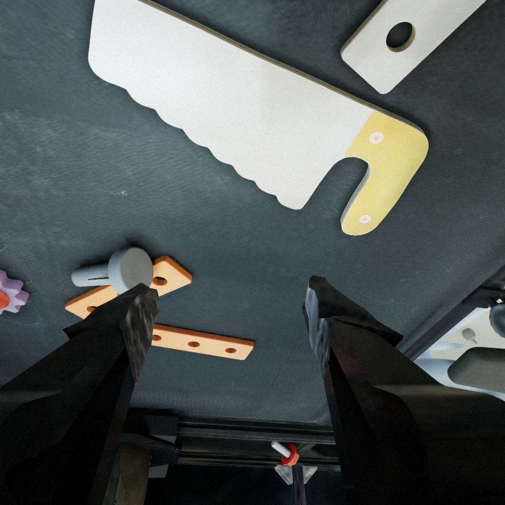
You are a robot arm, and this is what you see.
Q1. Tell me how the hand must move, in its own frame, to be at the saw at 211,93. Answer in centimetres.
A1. left 1.1 cm, up 5.8 cm and forward 7.2 cm

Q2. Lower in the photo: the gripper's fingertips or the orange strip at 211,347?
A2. the orange strip at 211,347

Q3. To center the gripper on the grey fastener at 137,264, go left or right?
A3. left

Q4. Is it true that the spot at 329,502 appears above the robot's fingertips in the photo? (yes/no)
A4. no

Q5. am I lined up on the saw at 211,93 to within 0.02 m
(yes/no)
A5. no

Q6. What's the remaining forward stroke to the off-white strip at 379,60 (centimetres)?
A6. 6.8 cm

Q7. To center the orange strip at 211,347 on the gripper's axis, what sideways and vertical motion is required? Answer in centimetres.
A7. left 3.1 cm and down 17.3 cm

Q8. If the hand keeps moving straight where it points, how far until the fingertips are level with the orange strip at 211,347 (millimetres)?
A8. 157 mm

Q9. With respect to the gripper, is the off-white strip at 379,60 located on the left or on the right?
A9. right

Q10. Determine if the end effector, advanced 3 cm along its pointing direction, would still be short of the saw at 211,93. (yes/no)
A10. yes

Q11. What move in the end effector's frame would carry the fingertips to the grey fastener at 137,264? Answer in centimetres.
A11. left 6.8 cm, down 5.0 cm and forward 10.3 cm

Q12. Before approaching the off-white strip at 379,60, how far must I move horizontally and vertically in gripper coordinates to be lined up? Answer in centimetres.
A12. right 6.2 cm and up 7.1 cm

